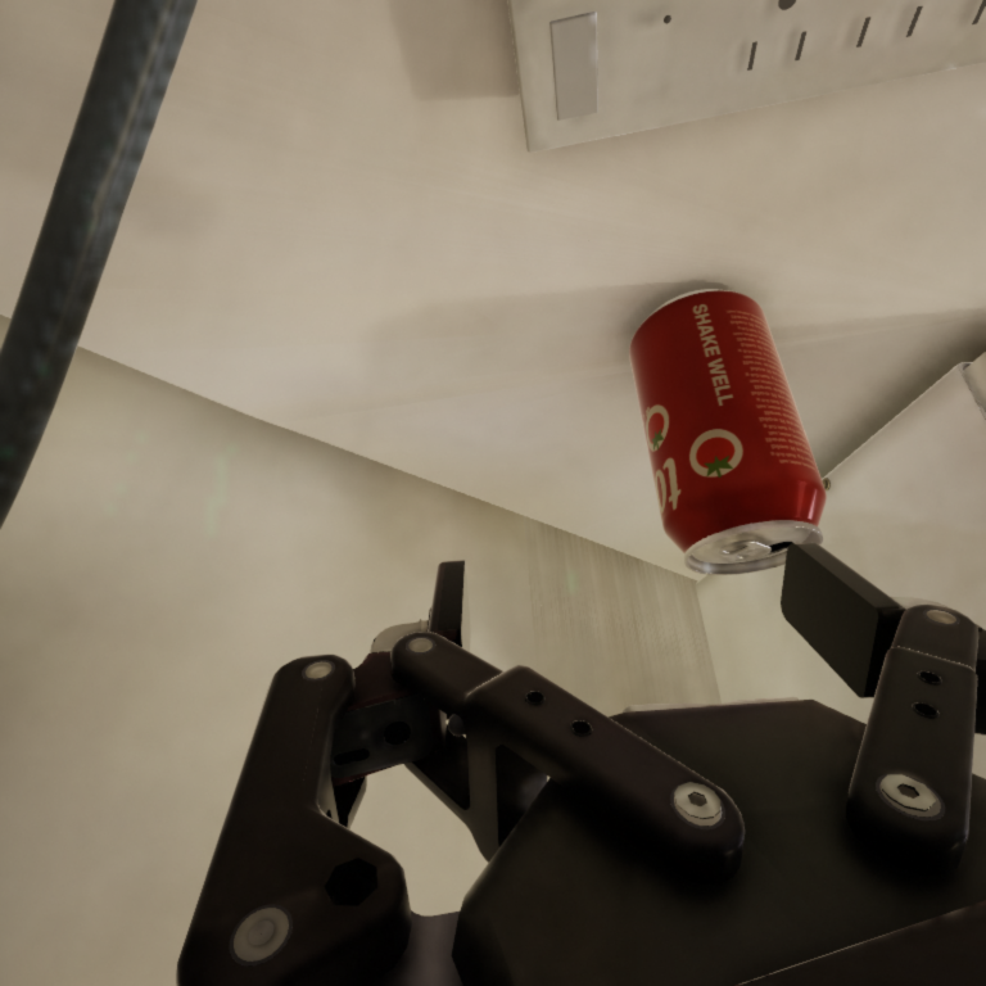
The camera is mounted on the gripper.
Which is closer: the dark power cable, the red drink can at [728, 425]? dark power cable
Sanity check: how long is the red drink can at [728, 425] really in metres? 0.130
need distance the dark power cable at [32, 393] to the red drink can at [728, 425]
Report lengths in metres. 0.222
